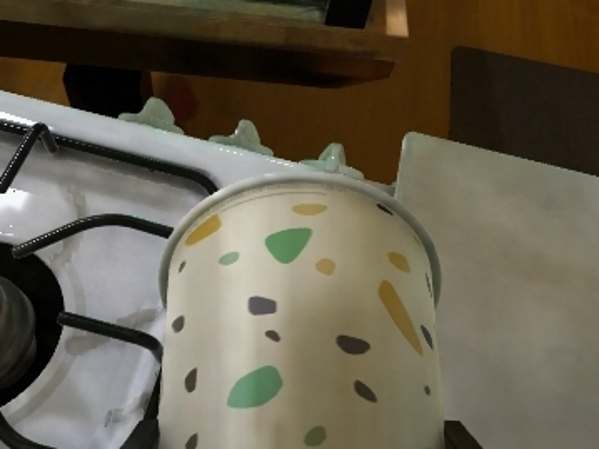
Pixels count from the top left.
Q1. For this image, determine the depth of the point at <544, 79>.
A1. 174.1 cm

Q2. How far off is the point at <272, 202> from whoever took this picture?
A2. 17.7 cm

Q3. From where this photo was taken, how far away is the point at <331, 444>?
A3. 12.5 cm

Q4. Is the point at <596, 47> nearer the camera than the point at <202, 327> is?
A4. no

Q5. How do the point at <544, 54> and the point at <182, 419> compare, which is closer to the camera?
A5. the point at <182, 419>

